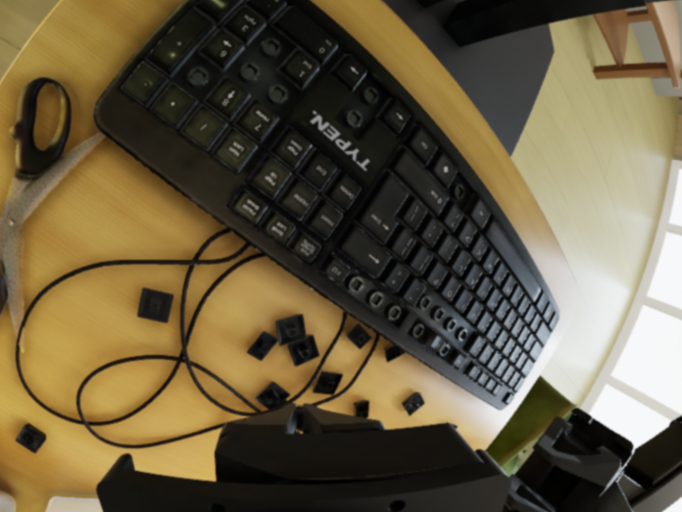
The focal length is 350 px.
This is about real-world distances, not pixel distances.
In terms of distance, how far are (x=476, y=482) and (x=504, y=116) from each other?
0.700 meters

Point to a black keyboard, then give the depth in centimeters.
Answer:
(284, 109), 17.5 centimeters

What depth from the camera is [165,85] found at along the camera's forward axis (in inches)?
5.56

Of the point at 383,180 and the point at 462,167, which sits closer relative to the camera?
the point at 383,180

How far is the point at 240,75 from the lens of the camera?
157 millimetres

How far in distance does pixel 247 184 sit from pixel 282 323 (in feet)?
0.296

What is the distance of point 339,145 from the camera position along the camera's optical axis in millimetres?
187

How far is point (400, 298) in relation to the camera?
0.229 meters

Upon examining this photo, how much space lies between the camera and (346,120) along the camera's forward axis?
7.39 inches

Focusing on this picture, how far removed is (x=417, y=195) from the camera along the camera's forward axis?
8.47 inches

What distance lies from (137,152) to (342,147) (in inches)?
4.21

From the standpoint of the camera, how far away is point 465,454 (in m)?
0.078

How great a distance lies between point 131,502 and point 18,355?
0.547ft

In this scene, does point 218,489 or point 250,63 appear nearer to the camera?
point 218,489

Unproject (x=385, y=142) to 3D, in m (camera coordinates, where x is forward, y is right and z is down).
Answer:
(0.199, 0.027, -0.066)

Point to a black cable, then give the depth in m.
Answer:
[204,298], 0.188 m

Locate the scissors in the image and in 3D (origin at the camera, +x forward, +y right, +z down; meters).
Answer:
(33, 162), at (0.123, -0.151, -0.047)

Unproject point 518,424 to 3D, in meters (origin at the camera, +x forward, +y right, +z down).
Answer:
(0.497, 0.305, 0.276)

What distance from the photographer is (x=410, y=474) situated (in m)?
0.072
